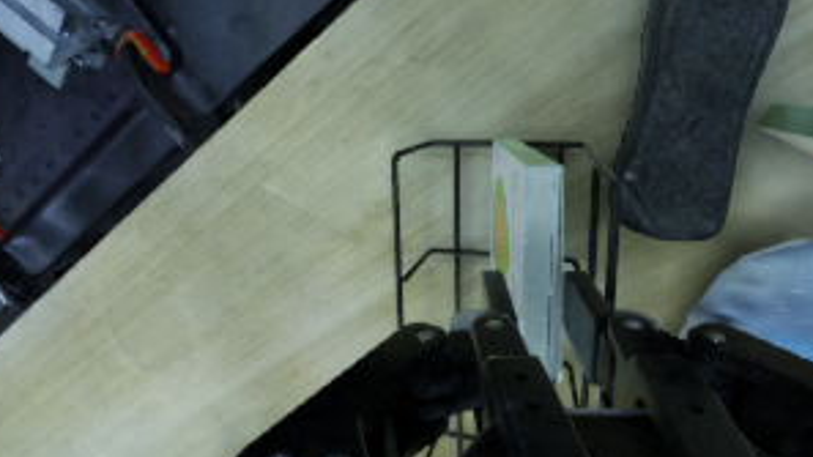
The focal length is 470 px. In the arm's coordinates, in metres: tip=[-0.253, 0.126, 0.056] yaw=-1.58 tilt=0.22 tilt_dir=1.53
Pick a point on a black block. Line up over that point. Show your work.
Black block: pixel (682, 99)
Going straight down, the gripper lands at: (533, 289)
Offset right in the picture ≈ 0.060 m
Offset up in the picture ≈ 0.066 m
Picture right, in the arm's axes = (cos(yaw), sin(yaw)) = (cos(-1.58), sin(-1.58)) = (-0.009, -1.000)
Picture up, in the arm's axes = (-sin(yaw), cos(yaw)) = (1.000, -0.009)
Move = offset right × picture right + offset up × picture up = 0.060 × (-0.009, -1.000) + 0.066 × (1.000, -0.009) = (0.065, -0.061) m
Goal = tip + move = (-0.253, 0.126) + (0.065, -0.061) = (-0.188, 0.065) m
Length of the move = √(0.065² + (-0.061)²) = 0.089 m
Lined up to begin with (within 0.02 m)? 0.089 ≥ 0.02, so no
